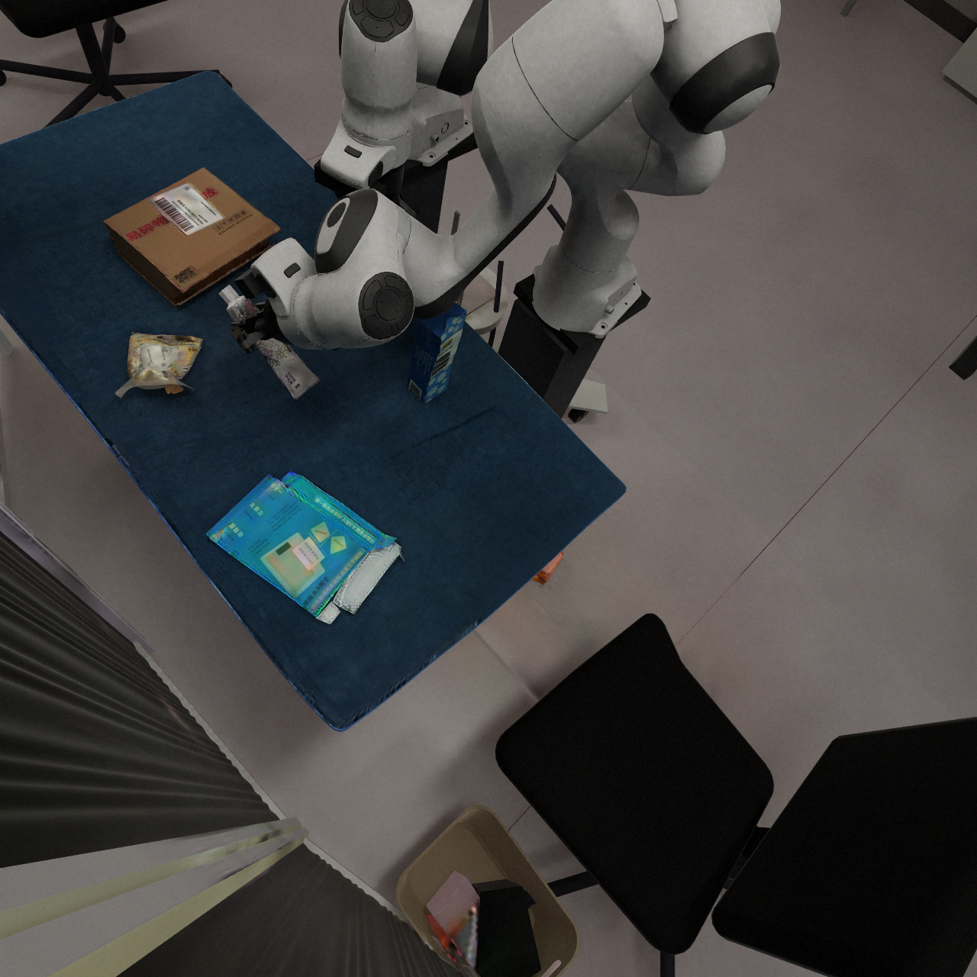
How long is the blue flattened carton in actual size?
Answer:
23.6 cm
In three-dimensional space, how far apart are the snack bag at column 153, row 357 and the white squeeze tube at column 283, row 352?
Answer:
21.3 cm
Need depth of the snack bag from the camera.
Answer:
102.8 cm
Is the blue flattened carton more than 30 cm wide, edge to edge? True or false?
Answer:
false
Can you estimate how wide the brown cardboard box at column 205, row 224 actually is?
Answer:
21.8 cm
